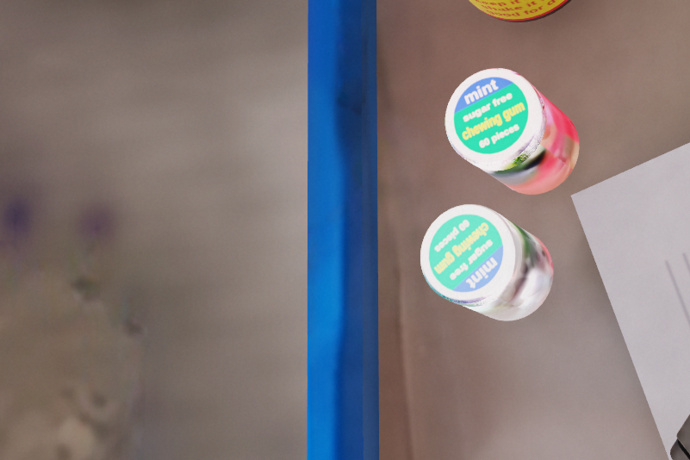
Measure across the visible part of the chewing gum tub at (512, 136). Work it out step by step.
Physical size ≈ 5.0 cm
Edges: (486, 172), (539, 92)
Apparent size = sqrt((539 - 486)^2 + (172 - 92)^2) = 96 px
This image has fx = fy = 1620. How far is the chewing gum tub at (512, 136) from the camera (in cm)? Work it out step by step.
Depth = focal length * physical size / apparent size = 1620 * 5.0 / 96 = 84.4 cm
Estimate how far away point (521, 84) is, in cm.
82.5
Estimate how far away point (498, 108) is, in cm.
82.7
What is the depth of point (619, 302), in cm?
86.1
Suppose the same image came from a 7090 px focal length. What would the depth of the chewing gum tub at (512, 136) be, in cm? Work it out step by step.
Depth = focal length * physical size / apparent size = 7090 * 5.0 / 96 = 369.3 cm
